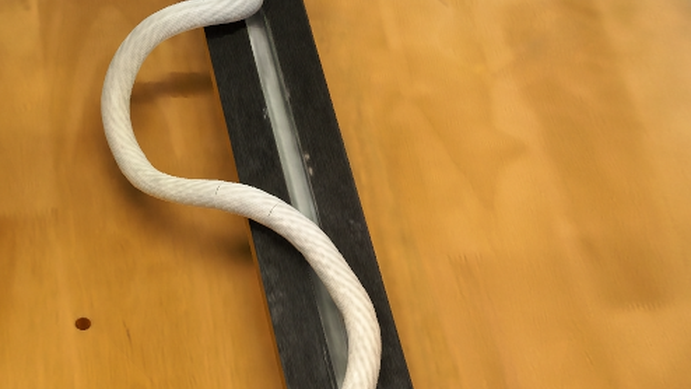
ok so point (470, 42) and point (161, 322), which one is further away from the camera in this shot Point (470, 42).
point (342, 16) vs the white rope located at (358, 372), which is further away Point (342, 16).
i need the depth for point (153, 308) 43 inches.
